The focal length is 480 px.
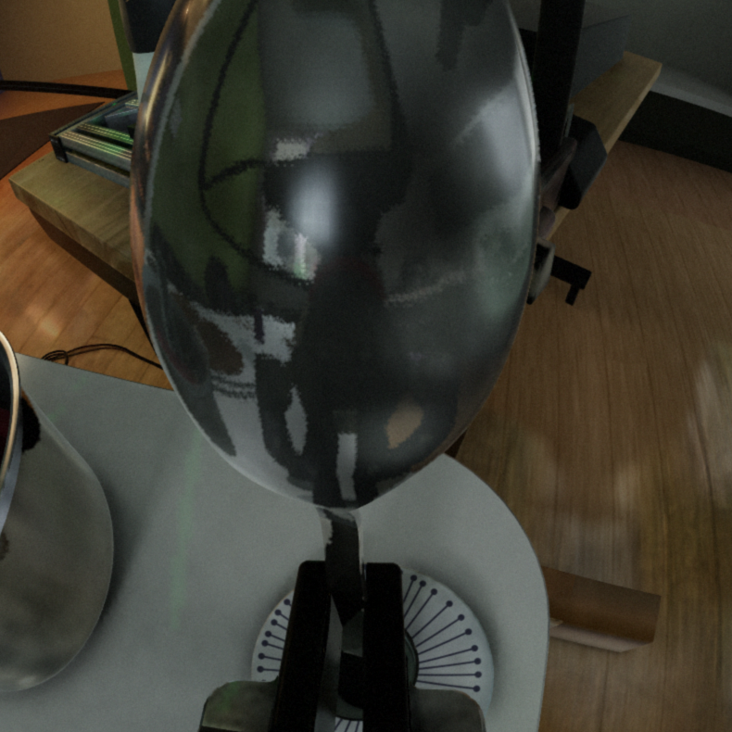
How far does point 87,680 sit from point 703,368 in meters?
1.524

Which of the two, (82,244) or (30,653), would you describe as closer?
(30,653)

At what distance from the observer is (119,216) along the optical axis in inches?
15.08

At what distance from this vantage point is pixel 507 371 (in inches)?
47.58

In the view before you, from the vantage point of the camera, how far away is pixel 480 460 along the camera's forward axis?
104.9 cm

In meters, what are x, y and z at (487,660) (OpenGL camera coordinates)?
(0.050, -0.125, -0.173)

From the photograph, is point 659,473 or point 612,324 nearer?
point 659,473

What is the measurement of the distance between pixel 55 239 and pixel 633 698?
1.232 m

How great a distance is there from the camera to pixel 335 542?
66mm

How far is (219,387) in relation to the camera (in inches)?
1.27

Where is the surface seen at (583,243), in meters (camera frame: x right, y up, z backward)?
(0.776, 0.438, -1.557)

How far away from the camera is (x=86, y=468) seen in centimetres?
21.9

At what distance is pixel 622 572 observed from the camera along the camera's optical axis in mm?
851

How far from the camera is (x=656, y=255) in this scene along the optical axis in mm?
1517

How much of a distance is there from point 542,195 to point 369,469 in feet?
1.040

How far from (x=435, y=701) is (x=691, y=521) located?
45.84 inches

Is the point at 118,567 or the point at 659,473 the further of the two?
the point at 659,473

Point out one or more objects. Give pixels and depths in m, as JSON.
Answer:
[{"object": "teaspoon", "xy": [408, 195], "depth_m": 0.024}, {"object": "brown carton", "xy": [571, 610], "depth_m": 0.692}]
